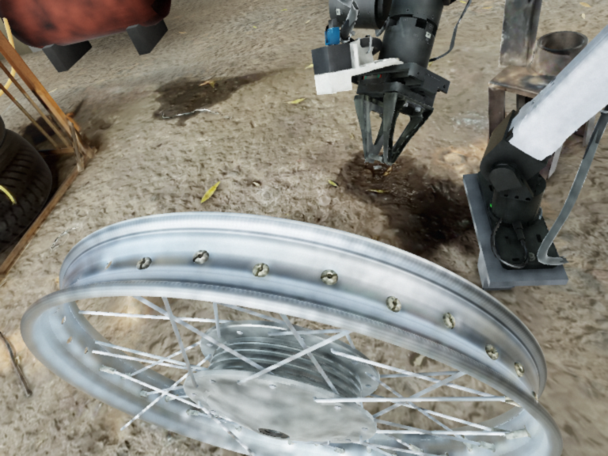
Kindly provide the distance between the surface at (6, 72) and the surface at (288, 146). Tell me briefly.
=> It comes to 85.2 centimeters.
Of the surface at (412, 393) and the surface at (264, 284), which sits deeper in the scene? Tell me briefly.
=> I think the surface at (412, 393).
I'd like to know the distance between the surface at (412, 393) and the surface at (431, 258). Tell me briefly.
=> 27.0 centimeters
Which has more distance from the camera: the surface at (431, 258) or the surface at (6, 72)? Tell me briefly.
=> My answer is the surface at (6, 72).
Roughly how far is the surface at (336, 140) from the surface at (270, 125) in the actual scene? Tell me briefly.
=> It's about 25.1 centimeters.
